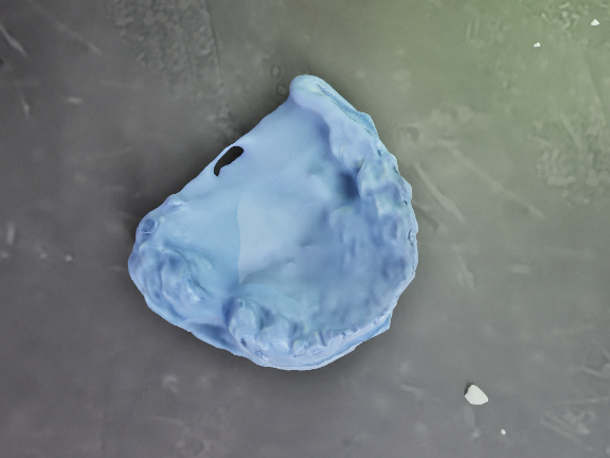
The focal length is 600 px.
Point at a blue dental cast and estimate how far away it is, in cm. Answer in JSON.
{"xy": [298, 221], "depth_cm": 15.9}
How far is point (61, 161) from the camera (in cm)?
17.3
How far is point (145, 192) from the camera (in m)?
0.170
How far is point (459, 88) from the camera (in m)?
0.172
